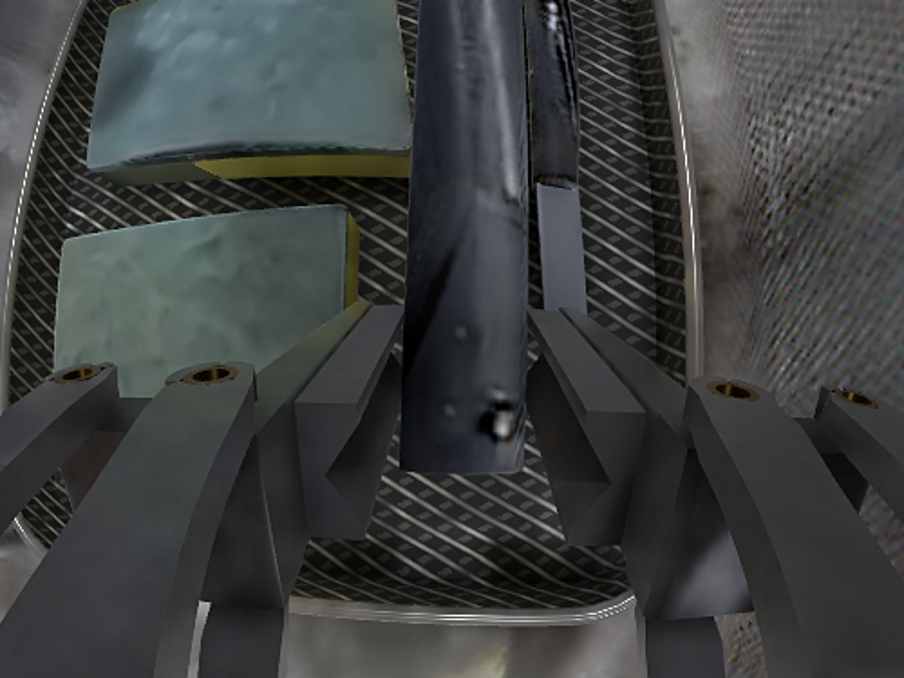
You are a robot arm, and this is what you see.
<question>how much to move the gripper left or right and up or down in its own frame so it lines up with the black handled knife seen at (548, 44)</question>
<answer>Right: 0.028 metres, then up: 0.090 metres.</answer>
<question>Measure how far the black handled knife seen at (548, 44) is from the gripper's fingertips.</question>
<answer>~0.113 metres.</answer>
